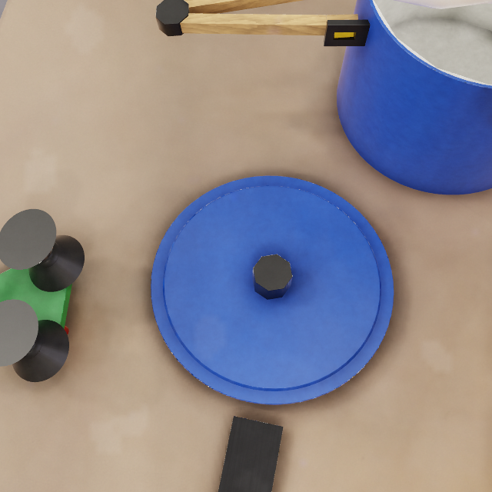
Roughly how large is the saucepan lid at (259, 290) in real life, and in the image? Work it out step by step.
Actual span ≈ 16.1 cm
Edges: (150, 290), (393, 290)
Apparent span = 393 − 150 = 243 px
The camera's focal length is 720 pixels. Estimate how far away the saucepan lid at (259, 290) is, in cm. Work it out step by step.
Depth = focal length × actual span / apparent span = 720 × 16.1 / 243 = 47.7 cm
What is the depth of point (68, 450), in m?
0.46
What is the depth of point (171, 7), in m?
0.46
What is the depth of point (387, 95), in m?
0.45
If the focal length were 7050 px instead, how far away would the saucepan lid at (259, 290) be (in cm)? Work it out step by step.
Depth = focal length × actual span / apparent span = 7050 × 16.1 / 243 = 467.1 cm
